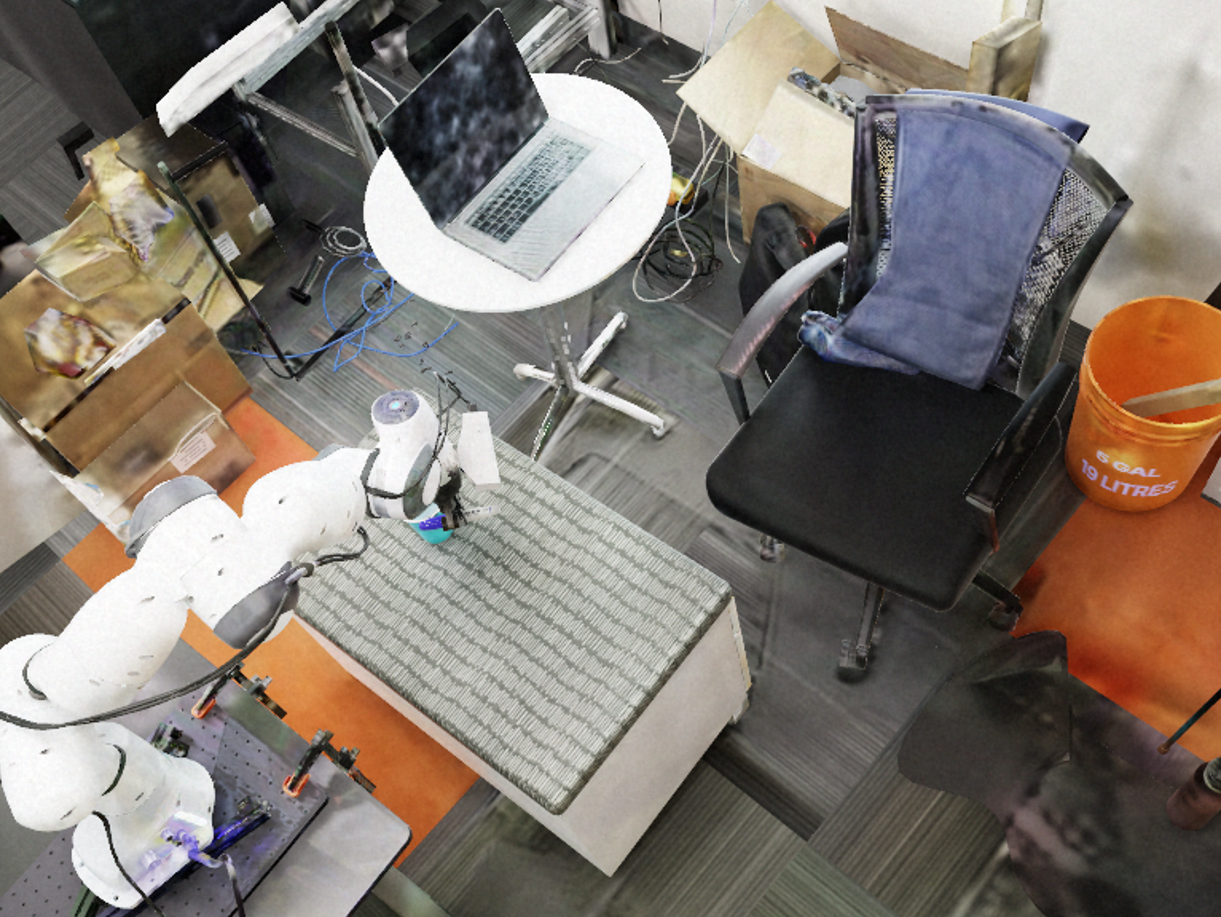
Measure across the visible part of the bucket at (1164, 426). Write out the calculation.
True size: about 31.7 cm
Edges: (1120, 306), (1217, 435)
Size in the image = sqrt((1217 - 1120)^2 + (435 - 306)^2) = 161 px
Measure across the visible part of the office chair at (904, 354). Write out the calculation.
True size: about 80.1 cm
Edges: (846, 572), (973, 100)
Size in the image = sqrt((973 - 846)^2 + (572 - 100)^2) = 489 px
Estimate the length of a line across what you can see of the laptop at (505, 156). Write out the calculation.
True size: about 38.8 cm
Edges: (425, 76), (581, 232)
Size in the image = sqrt((581 - 425)^2 + (232 - 76)^2) = 221 px
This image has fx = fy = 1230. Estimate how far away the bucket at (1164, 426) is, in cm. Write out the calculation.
Distance from the camera = focal length * true size / size in the image = 1230 * 31.7 / 161 = 242.2 cm
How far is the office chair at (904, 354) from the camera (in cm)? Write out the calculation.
Distance from the camera = focal length * true size / size in the image = 1230 * 80.1 / 489 = 201.5 cm
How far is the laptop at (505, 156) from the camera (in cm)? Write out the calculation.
Distance from the camera = focal length * true size / size in the image = 1230 * 38.8 / 221 = 215.9 cm
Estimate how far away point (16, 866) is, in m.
1.86
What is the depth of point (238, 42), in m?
2.56
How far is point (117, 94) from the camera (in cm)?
327.7
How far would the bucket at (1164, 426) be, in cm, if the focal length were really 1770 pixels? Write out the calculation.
Distance from the camera = focal length * true size / size in the image = 1770 * 31.7 / 161 = 348.5 cm
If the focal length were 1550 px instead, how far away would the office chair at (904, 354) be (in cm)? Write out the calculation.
Distance from the camera = focal length * true size / size in the image = 1550 * 80.1 / 489 = 253.9 cm
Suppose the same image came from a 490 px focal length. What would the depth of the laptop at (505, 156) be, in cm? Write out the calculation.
Distance from the camera = focal length * true size / size in the image = 490 * 38.8 / 221 = 86.0 cm
